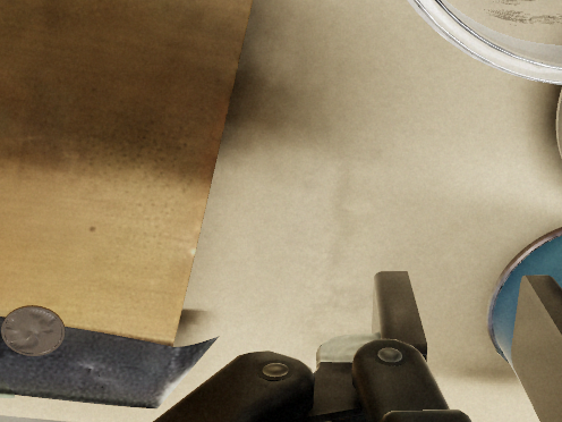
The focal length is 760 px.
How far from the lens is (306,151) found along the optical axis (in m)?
0.238

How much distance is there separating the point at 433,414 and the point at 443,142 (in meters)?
0.156

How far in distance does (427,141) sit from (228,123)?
0.210 feet

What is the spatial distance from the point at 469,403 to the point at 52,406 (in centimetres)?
15.7

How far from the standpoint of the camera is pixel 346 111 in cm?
23.3

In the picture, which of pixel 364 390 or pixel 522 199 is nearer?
pixel 364 390

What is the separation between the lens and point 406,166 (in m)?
0.245

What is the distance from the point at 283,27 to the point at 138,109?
0.049 metres

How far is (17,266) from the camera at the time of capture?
220 mm

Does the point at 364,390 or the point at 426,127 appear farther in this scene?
the point at 426,127

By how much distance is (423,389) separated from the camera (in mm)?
112

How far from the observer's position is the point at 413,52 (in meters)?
0.227

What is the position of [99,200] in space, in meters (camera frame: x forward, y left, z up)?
(0.213, 0.050, 0.003)

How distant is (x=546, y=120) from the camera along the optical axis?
24.4cm

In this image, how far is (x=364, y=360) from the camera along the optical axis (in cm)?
12.0

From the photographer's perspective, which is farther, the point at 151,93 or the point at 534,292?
the point at 151,93

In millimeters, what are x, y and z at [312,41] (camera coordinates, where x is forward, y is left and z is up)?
(221, -9, 49)

